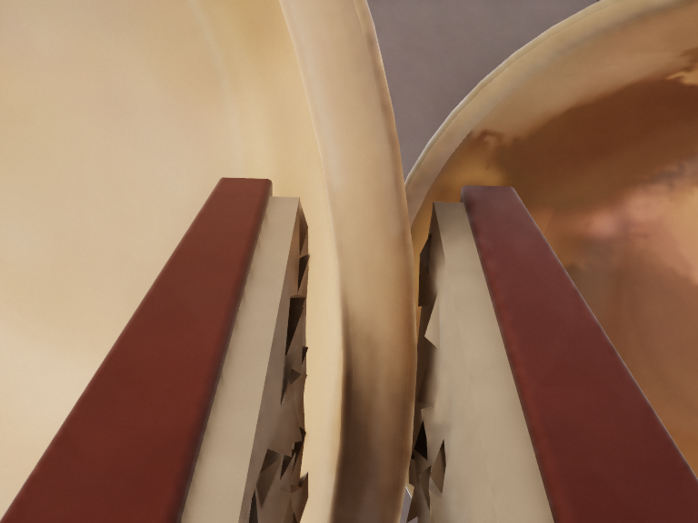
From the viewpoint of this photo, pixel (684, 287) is 184 mm away.
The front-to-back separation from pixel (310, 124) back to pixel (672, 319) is 100 mm.
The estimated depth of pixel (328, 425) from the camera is 79 mm.
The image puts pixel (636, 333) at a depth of 191 mm.
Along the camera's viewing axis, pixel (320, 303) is 89 mm out.
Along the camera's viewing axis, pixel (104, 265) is 120 mm out.
